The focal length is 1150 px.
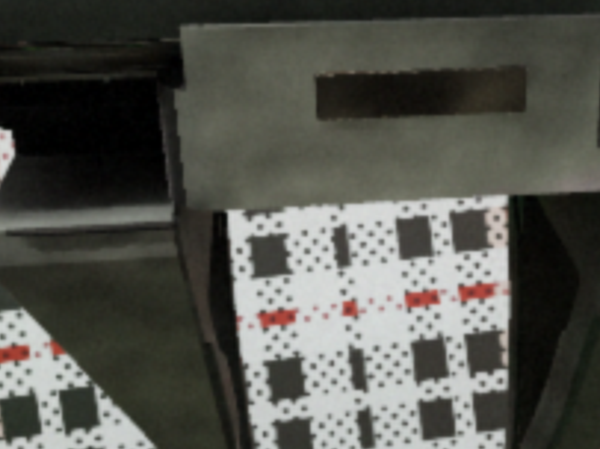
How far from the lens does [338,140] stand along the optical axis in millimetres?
122

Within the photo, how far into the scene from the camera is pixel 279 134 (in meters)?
0.122

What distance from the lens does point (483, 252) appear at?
0.635m

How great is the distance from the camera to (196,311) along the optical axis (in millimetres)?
135

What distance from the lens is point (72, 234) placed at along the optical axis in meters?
0.125

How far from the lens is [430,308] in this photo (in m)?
0.637

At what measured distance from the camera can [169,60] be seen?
0.419 ft

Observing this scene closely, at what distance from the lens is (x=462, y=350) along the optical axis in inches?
25.03

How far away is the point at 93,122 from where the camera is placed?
0.143m
